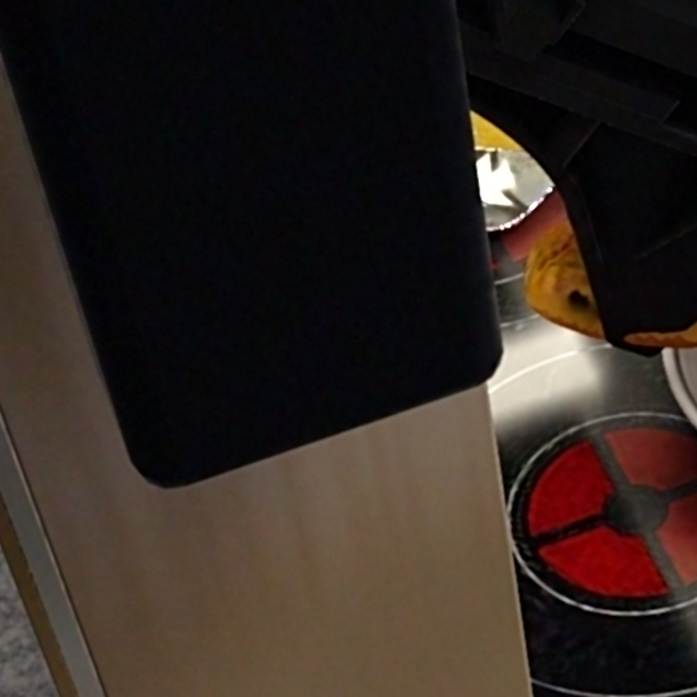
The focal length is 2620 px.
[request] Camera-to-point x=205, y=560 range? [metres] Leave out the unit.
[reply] 0.426
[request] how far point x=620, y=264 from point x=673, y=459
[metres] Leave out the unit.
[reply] 0.092
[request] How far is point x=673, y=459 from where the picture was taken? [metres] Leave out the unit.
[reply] 0.624
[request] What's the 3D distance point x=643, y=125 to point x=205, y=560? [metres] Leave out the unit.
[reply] 0.125
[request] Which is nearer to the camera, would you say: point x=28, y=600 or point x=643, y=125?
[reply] point x=28, y=600
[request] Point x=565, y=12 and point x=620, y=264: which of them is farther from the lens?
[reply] point x=620, y=264
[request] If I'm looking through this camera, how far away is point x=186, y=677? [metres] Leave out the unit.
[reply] 0.446
